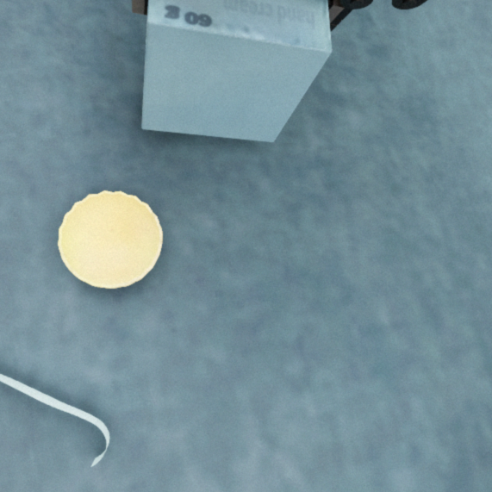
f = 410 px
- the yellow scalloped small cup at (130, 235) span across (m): 0.047
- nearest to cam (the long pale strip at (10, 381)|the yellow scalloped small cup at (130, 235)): long pale strip
